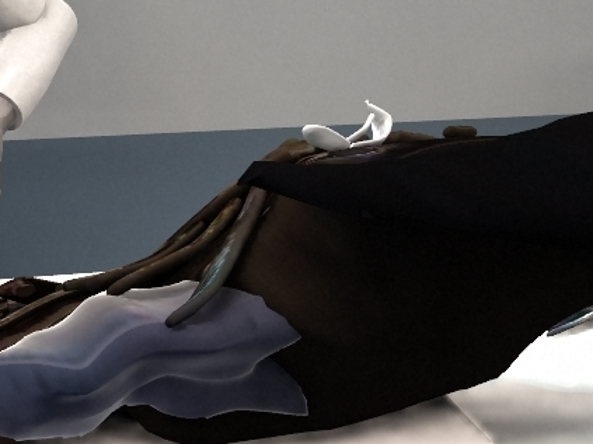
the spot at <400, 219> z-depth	11.8 feet
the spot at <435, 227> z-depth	11.9 feet
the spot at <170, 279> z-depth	12.5 feet
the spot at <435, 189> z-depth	11.8 feet
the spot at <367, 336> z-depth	12.2 feet
